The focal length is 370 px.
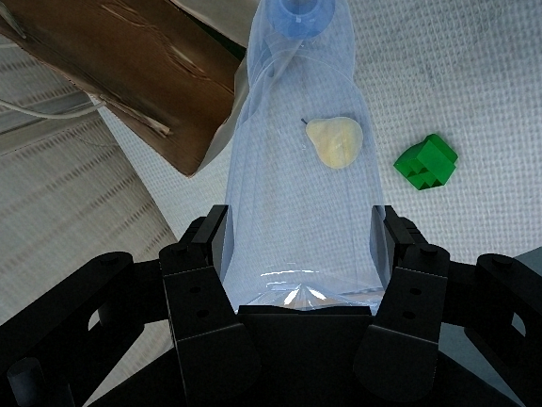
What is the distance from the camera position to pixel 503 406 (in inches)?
2.33

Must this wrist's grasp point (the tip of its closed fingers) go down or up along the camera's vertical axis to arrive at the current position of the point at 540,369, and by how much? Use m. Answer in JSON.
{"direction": "down", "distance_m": 0.026}

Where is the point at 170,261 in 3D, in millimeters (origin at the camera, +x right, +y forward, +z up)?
(-28, 106, -16)

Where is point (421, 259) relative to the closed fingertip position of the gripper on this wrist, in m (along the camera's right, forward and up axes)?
(0.030, -0.050, -0.005)

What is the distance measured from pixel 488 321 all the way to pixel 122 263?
0.103m

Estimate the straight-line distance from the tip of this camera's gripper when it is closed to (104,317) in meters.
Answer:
0.078

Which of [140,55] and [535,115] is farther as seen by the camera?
[535,115]

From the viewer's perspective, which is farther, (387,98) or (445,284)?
(387,98)

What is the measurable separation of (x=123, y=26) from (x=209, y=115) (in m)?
0.155

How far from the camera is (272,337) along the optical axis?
77 millimetres

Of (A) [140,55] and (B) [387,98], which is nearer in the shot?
(A) [140,55]

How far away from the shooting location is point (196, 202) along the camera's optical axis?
72.4 centimetres

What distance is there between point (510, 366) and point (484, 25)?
0.509 m

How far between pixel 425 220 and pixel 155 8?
52.6 centimetres

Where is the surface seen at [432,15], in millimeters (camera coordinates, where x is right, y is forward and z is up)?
(212, 475, 246)

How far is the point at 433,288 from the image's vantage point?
0.264ft

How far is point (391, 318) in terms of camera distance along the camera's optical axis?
0.072m

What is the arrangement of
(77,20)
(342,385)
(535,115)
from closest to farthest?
(342,385)
(77,20)
(535,115)

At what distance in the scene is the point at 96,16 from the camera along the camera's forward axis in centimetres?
43.9

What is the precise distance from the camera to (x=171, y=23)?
52.4cm

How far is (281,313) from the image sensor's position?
8.6cm

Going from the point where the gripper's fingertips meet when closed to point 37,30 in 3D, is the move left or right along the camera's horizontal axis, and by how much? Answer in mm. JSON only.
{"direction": "left", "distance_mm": 238}

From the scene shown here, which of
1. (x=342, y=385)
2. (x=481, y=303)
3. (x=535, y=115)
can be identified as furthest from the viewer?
(x=535, y=115)

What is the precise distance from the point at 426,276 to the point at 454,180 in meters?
0.548

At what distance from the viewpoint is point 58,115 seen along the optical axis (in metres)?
0.322

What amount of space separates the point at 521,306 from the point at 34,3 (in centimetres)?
50.6

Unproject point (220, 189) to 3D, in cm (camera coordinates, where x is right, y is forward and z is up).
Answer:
(-9.3, 69.5, 2.5)
